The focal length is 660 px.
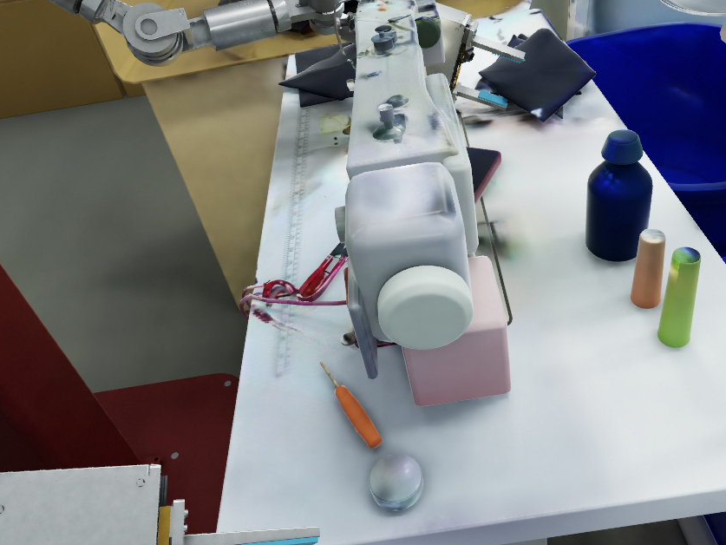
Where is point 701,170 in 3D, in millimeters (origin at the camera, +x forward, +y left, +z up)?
(1406, -755, 227)

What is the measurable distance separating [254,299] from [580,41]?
93.4 cm

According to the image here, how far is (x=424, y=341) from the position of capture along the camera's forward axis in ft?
1.705

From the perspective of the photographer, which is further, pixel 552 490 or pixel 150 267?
pixel 150 267

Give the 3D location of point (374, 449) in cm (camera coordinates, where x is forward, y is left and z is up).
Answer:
(61.0, -1.1, -16.0)

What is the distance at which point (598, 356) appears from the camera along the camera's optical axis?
0.635m

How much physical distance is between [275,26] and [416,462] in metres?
0.678

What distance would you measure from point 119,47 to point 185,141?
235mm

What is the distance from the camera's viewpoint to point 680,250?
566 millimetres

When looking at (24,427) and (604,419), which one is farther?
(24,427)

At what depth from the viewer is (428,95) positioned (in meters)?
0.641

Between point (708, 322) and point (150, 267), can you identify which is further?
point (150, 267)

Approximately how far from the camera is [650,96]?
137.8cm

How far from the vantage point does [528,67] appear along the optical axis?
1.053m

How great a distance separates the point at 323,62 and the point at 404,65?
23.50 inches

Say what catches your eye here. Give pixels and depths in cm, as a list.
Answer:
- dark blue bottle [618, 206]: 66.7 cm
- fabric pouch [546, 90]: 99.3 cm
- orange thread spool [649, 280]: 64.0 cm
- white sewing machine [400, 161]: 56.1 cm

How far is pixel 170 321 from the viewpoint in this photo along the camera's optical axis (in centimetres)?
189.0

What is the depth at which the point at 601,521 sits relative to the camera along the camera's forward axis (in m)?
0.542
